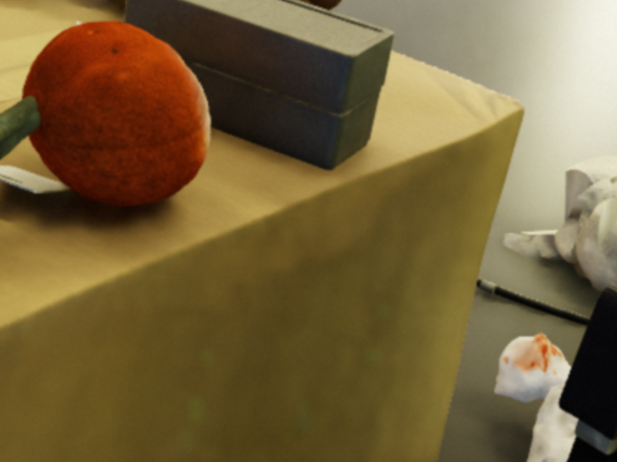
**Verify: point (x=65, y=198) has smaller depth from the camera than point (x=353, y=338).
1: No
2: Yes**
2: Yes

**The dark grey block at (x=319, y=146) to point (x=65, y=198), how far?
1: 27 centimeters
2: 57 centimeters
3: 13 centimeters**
3: 13 centimeters

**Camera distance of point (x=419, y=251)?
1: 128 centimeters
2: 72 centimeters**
2: 72 centimeters

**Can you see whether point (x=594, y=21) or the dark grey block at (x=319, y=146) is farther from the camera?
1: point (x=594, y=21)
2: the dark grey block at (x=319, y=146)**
1: point (x=594, y=21)

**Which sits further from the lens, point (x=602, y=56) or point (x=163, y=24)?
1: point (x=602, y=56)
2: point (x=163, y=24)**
1: point (x=602, y=56)

